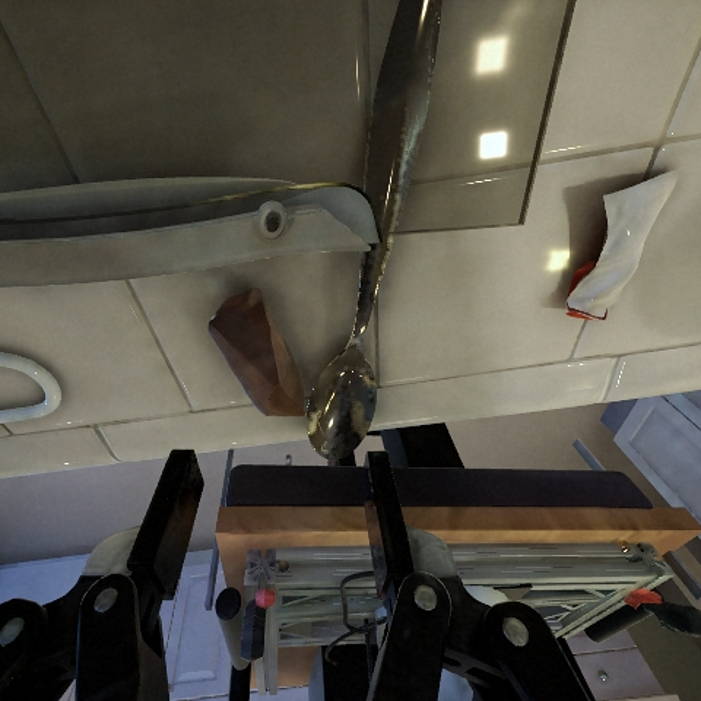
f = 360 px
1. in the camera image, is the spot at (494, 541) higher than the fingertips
No
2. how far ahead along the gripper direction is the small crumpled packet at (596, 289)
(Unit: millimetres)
73 mm
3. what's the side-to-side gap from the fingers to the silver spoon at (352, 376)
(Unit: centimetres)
Right: 3 cm
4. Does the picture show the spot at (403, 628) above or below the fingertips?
Below
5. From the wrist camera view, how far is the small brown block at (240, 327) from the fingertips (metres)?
0.05 m
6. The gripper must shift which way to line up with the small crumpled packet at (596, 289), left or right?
Right
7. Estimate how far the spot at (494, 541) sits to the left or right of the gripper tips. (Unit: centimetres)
Right: 23 cm
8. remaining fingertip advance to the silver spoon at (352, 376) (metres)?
0.07 m
